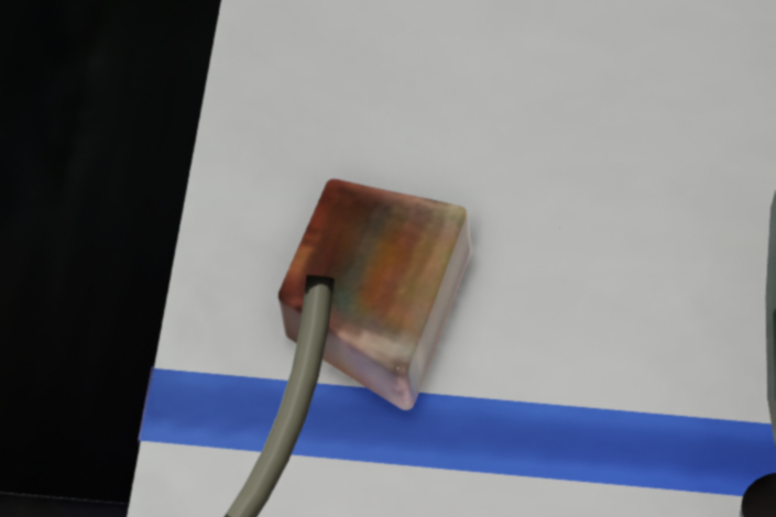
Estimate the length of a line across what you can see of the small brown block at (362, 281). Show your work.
Physical span ≈ 4.2 cm
Edge pixels: (295, 255), (448, 314)
Span in the image = √((448 - 295)² + (314 - 255)²) = 164 px
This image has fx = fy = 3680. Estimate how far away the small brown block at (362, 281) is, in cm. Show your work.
Depth = focal length × physical span / span in the image = 3680 × 4.2 / 164 = 94.2 cm
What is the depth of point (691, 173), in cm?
96.3
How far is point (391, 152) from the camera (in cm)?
97.0
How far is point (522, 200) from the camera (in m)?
0.96
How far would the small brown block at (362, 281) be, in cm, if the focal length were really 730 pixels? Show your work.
Depth = focal length × physical span / span in the image = 730 × 4.2 / 164 = 18.7 cm
